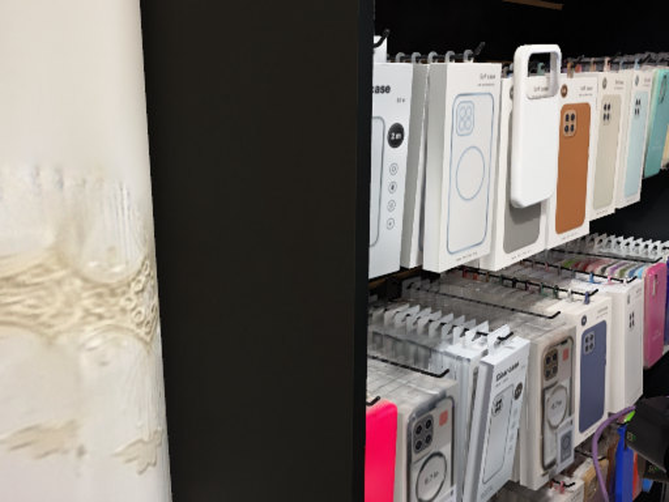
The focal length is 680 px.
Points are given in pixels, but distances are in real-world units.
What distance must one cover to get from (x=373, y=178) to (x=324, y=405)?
0.182 metres

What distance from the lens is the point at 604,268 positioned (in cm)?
105.4

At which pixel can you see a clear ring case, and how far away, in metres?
[545,441], 0.811 metres

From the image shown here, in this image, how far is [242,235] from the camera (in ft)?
1.802

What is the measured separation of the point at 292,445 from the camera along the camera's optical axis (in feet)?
1.837

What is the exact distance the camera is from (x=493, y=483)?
769 mm

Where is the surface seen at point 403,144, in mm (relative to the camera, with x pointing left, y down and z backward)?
(-56, -87, -552)

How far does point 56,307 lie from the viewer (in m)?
0.585

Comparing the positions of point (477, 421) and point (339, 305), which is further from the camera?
point (477, 421)

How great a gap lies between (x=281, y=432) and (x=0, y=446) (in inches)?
10.79

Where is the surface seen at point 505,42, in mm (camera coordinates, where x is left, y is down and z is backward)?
(-273, -334, -1090)

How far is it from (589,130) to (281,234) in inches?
17.27

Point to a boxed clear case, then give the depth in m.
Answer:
(497, 394), 0.720 m

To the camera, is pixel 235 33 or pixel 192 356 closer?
pixel 235 33

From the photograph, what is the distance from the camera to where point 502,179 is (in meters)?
0.643

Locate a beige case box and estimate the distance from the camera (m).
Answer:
[609,140], 0.833 m

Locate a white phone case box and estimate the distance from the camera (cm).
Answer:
(451, 195), 57.5 cm

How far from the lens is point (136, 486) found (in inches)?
24.68

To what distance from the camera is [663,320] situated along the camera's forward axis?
106.2cm

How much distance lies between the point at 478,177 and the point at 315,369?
22.7 cm

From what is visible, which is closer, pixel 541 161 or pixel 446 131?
pixel 446 131
